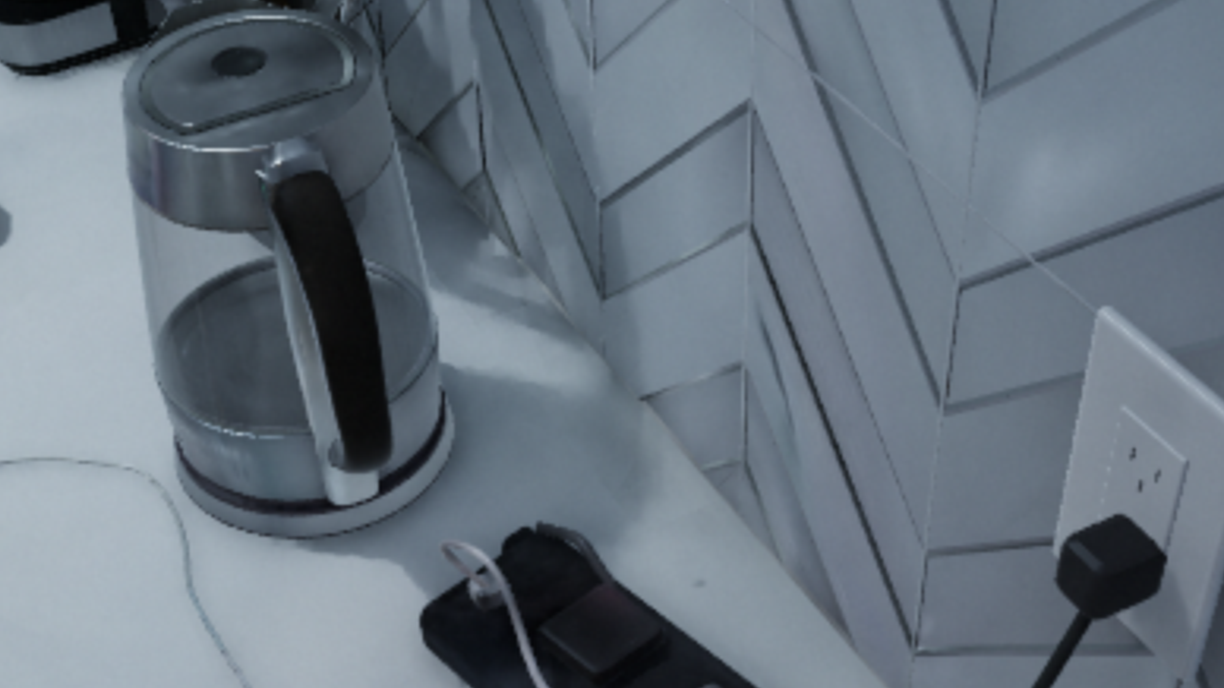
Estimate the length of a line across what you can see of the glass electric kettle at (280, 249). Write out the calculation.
Actual size: about 13.8 cm
Endpoints: (142, 271), (416, 228)
Size in pixels = sqrt((416 - 142)^2 + (271 - 228)^2) = 277 px
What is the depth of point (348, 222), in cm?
91.5
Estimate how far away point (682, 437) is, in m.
1.09
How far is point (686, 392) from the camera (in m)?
1.06
